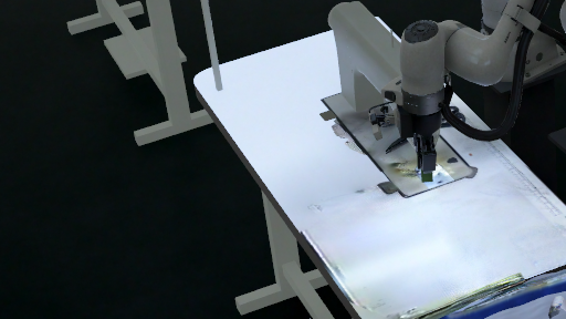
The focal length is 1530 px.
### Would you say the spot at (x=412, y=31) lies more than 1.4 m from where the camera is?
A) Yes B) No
A)

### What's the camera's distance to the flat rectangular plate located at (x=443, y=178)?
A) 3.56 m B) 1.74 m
A)

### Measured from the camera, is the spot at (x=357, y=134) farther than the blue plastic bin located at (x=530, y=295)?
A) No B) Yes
B)

